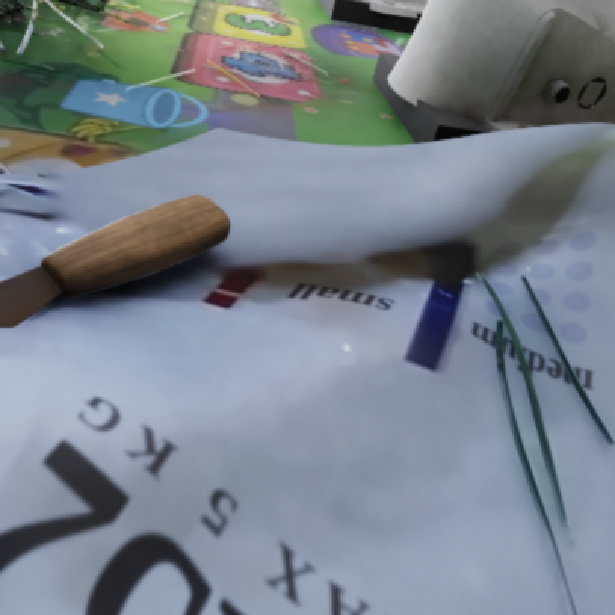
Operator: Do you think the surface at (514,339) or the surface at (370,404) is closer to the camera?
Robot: the surface at (370,404)
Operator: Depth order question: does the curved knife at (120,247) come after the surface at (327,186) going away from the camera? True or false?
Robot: false
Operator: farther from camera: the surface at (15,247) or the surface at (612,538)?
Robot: the surface at (15,247)
